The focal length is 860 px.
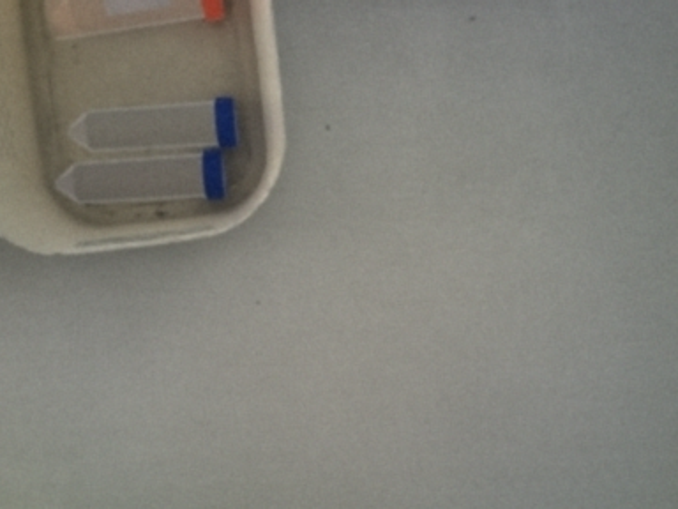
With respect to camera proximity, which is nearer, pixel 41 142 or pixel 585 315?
pixel 41 142

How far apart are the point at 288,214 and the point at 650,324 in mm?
286

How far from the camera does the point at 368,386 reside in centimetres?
63.3

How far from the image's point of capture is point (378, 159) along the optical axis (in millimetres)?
628

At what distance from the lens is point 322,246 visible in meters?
0.627

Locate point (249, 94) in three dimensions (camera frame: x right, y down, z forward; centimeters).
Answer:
(-6.3, -11.4, 61.5)

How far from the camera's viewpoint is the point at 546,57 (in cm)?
63.5

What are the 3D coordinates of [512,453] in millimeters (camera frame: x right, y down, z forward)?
(130, 149, 643)

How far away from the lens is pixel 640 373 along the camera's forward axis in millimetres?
648

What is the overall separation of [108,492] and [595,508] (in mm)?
361

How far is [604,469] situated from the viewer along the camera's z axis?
25.54 inches

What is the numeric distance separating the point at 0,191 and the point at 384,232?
0.854 feet

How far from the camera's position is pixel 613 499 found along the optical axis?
650 millimetres

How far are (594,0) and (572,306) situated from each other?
8.99 inches

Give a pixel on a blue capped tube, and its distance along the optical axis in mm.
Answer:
[188,182], 585 mm

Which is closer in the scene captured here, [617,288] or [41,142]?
[41,142]

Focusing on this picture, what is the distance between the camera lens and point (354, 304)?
63.0cm
